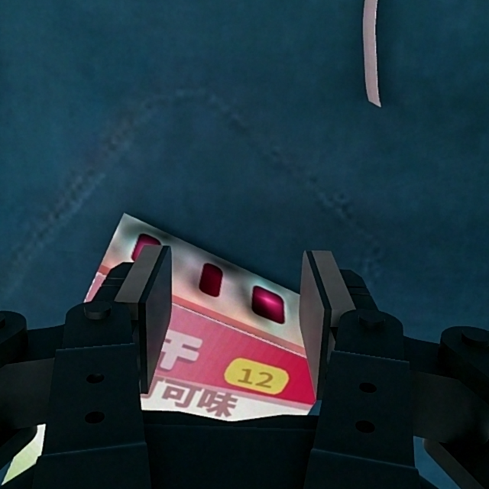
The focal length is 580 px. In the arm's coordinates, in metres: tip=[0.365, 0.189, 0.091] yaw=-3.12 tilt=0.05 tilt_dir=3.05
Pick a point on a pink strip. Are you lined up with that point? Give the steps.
Pink strip: at (369, 24)
Going straight down, the gripper lands at: (229, 187)
Gap right in the image ~ 0.050 m
Gap up in the image ~ 0.066 m
Image right, in the arm's axes = (cos(yaw), sin(yaw)) = (cos(-3.12), sin(-3.12)) = (-1.000, -0.022)
Image up, in the arm's axes = (-sin(yaw), cos(yaw)) = (0.022, -1.000)
Move = gap right * image right + gap up * image up = 0.050 * (-1.000, -0.022) + 0.066 * (0.022, -1.000) = (-0.049, -0.067) m
Target = tip + move = (0.365, 0.189) + (-0.049, -0.067) = (0.316, 0.122) m
Length of the move = sqrt((-0.049)**2 + (-0.067)**2) = 0.083 m
Lined up (within 0.02 m)? 0.083 >= 0.02, so no
